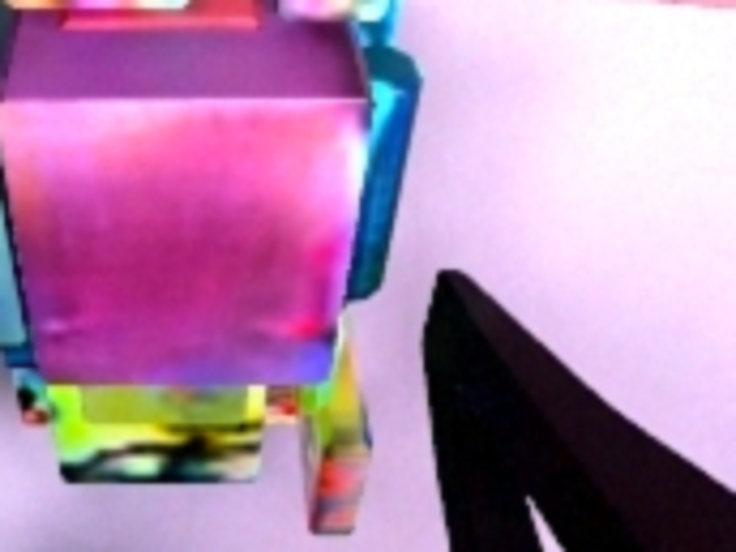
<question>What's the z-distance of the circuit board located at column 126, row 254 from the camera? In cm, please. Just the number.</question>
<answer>9.4</answer>
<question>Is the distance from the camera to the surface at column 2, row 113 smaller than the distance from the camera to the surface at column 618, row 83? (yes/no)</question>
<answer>Yes</answer>
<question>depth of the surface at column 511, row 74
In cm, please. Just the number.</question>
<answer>11.7</answer>
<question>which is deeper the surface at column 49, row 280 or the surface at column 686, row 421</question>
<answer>surface at column 686, row 421</answer>
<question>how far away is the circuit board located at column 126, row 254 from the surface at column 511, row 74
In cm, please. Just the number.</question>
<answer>5.2</answer>
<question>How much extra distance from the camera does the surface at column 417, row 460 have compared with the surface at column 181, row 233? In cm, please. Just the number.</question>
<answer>8.3</answer>
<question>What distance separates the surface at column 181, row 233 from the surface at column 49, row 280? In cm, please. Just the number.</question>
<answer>1.5</answer>
